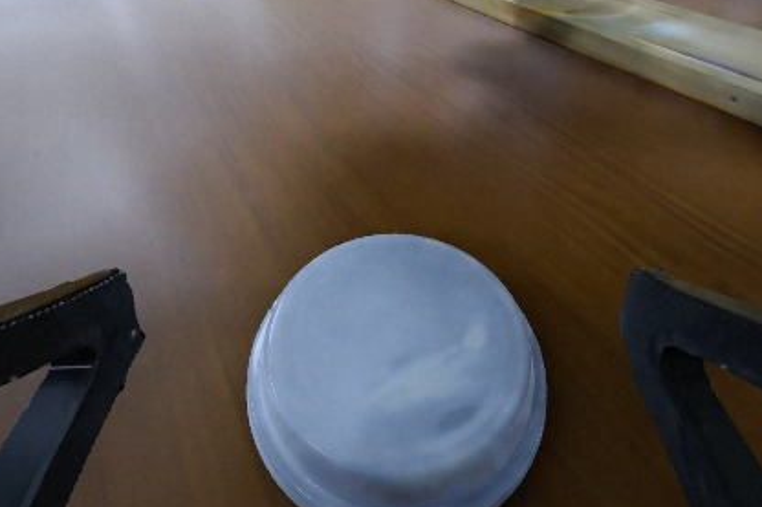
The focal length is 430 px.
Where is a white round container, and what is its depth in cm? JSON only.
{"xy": [405, 440], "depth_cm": 9.1}
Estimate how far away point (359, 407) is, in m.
0.10
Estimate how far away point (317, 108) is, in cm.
22.6
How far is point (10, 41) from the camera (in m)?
0.29
